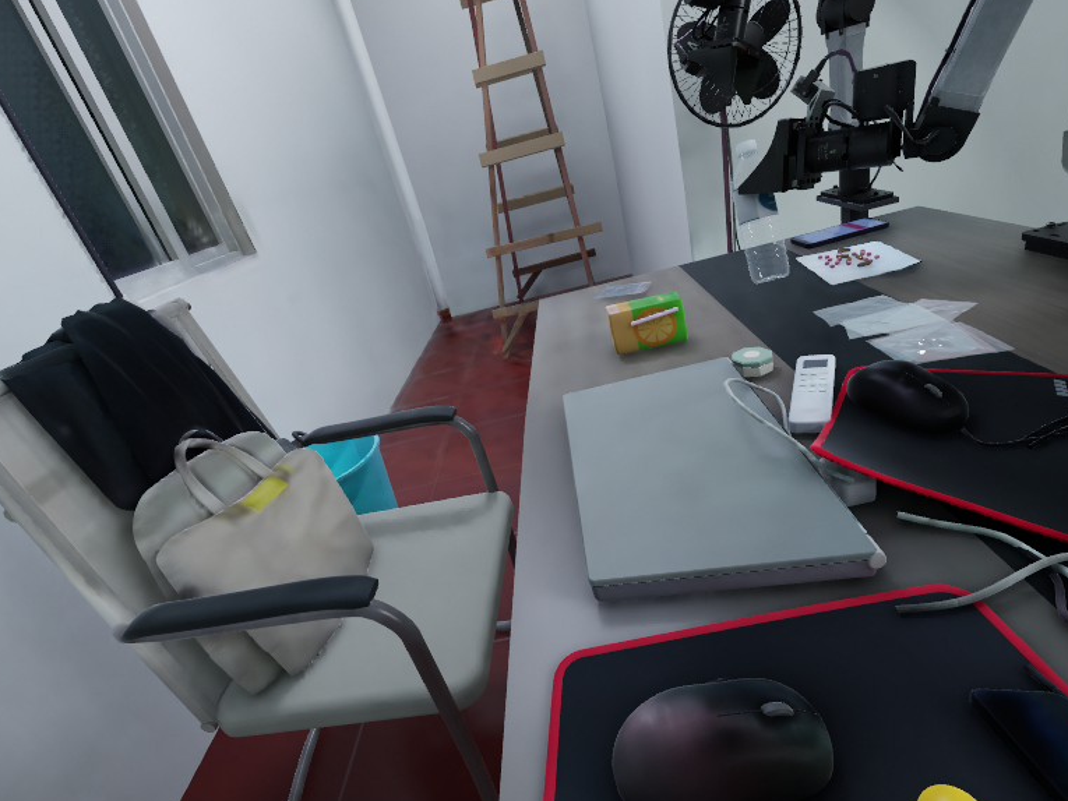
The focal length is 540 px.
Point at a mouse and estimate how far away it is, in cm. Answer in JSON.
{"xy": [785, 758], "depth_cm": 26.1}
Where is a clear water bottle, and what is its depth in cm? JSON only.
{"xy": [771, 260], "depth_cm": 88.8}
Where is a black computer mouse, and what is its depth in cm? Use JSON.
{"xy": [919, 398], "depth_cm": 48.6}
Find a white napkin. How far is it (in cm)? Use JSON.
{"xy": [843, 271], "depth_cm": 89.1}
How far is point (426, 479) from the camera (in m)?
2.141
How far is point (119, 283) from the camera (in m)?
1.426
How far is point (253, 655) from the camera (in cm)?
83.2
